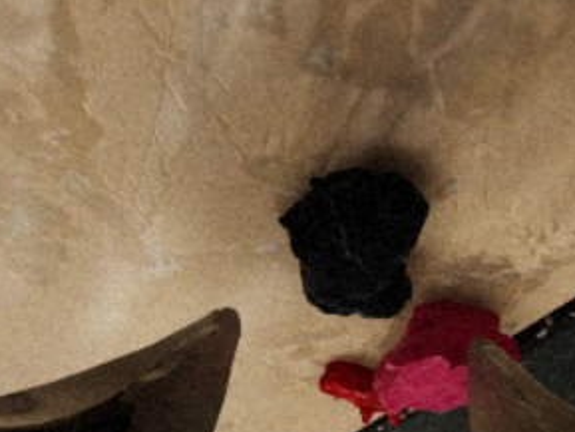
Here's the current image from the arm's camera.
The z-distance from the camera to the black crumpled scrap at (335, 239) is 14.7 cm.
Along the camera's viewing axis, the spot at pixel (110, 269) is 21.1 cm out.
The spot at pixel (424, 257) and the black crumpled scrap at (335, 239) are 4.2 cm apart.
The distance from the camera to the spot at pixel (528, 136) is 13.0 cm.
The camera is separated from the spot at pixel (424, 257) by 17.0 cm.
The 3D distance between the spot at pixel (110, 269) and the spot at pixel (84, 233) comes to 2.0 cm.
